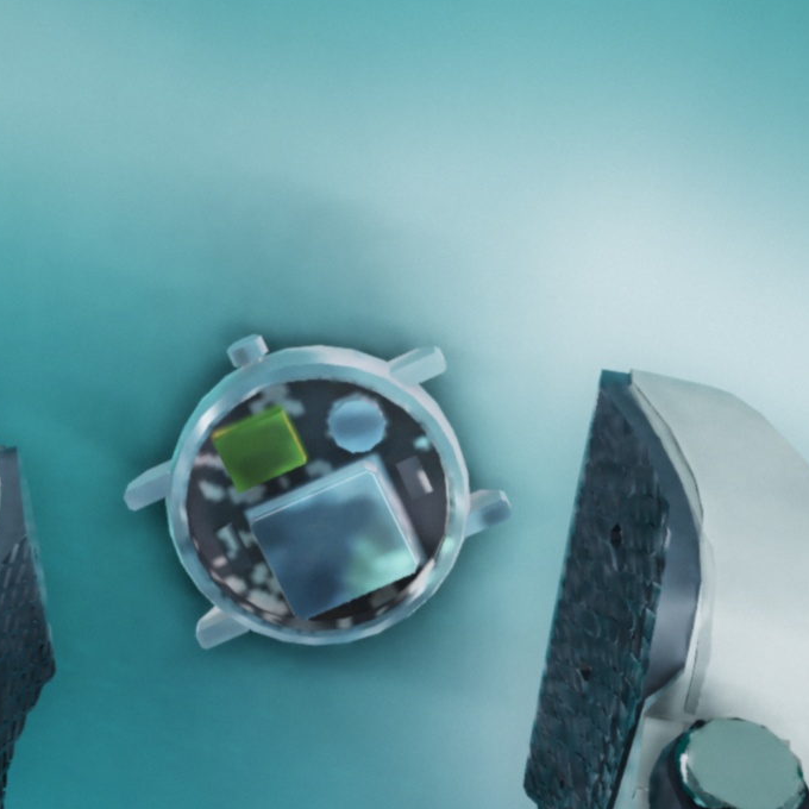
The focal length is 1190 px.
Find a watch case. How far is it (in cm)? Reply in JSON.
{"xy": [330, 552], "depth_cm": 14.4}
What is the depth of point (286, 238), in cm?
14.7
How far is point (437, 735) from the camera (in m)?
0.162
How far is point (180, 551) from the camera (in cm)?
14.5
